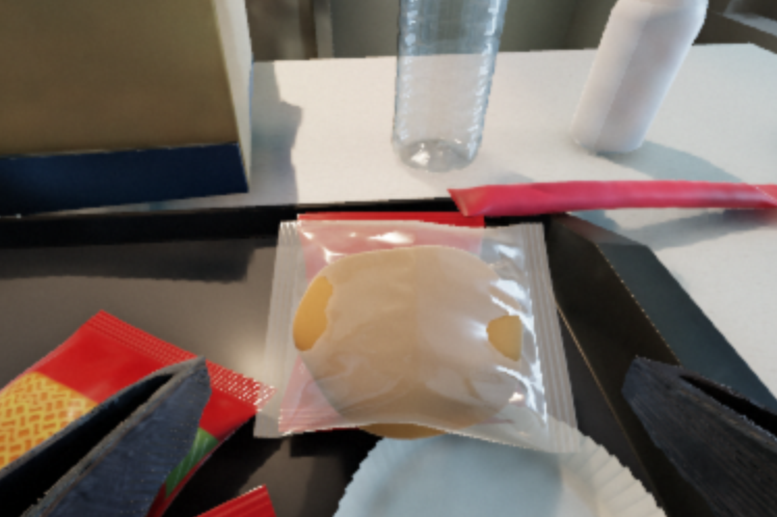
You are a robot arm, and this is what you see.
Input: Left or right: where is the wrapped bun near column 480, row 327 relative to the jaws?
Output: right
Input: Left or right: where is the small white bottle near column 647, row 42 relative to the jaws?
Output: right
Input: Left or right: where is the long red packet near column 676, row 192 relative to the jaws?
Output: right
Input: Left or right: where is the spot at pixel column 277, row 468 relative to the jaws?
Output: left
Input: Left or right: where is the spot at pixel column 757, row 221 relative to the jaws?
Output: right
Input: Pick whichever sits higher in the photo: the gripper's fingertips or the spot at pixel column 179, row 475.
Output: the gripper's fingertips
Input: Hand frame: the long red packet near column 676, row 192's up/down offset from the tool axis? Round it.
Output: 2 centimetres up
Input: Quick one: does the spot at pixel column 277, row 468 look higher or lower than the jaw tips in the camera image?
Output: lower
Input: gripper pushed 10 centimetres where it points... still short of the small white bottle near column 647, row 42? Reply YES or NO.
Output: YES
